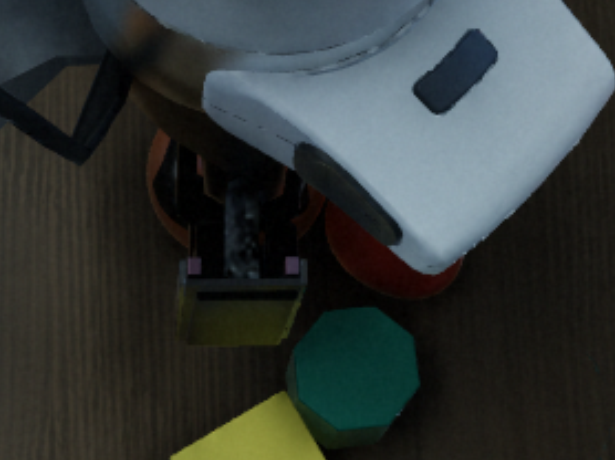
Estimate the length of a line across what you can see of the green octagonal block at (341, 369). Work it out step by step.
Physical span ~ 3.8 cm
Endpoints: (301, 338), (398, 414)
Span in pixels = sqrt((398 - 301)**2 + (414 - 338)**2) = 123 px
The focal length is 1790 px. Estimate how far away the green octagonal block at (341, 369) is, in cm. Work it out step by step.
Depth = focal length * physical span / span in pixels = 1790 * 3.8 / 123 = 55.3 cm
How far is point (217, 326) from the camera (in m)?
0.49
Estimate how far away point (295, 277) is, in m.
0.47
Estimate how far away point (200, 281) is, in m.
0.46
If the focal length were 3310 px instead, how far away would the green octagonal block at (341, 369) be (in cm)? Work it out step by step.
Depth = focal length * physical span / span in pixels = 3310 * 3.8 / 123 = 102.3 cm
